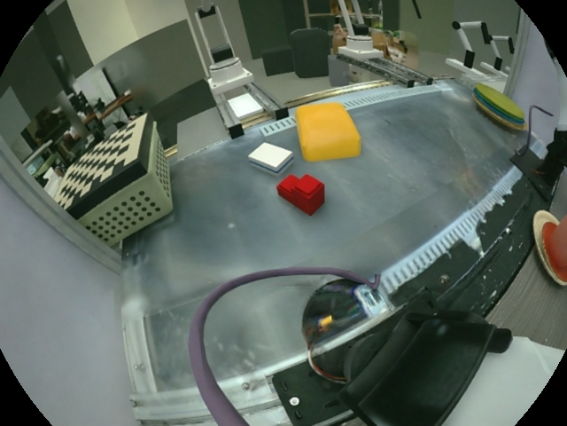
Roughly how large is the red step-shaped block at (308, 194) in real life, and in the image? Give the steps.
True span ≈ 6.6 cm
Opposite edges: (284, 178), (323, 204)
Apparent span = √((323 − 284)² + (204 − 178)²) = 47 px
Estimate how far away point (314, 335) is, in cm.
20.0
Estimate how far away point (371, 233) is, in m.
0.263
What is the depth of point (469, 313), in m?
0.085
